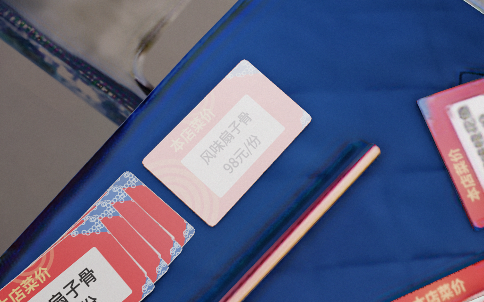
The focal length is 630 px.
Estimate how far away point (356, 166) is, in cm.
37.5
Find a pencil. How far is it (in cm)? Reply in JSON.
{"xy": [318, 205], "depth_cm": 36.7}
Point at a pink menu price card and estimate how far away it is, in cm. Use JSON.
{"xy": [219, 157], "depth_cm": 37.4}
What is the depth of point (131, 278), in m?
0.349
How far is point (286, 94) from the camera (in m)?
0.389
